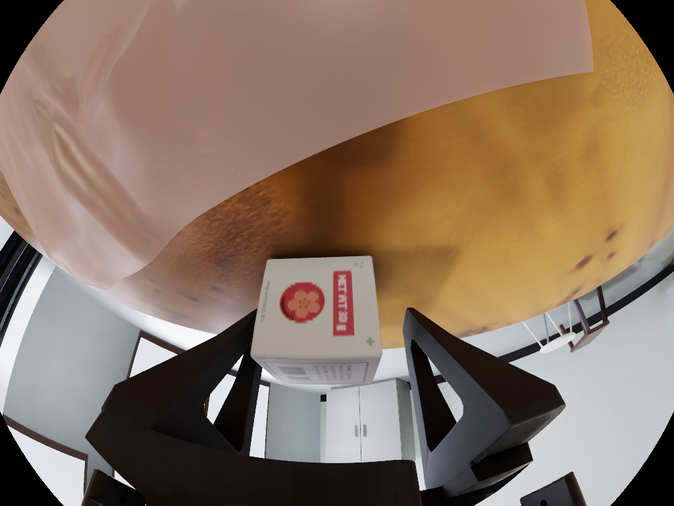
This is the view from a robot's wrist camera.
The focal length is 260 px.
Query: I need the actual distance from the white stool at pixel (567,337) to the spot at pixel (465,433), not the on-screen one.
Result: 1827mm
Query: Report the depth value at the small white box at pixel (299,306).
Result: 90mm
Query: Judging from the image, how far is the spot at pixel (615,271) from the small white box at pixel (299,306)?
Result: 252mm
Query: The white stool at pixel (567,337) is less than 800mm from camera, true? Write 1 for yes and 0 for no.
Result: 0
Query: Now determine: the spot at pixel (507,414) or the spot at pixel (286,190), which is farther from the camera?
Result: the spot at pixel (286,190)
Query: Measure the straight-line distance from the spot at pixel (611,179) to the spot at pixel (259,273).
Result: 177mm
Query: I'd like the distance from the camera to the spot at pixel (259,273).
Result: 115mm
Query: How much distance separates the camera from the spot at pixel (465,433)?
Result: 51mm
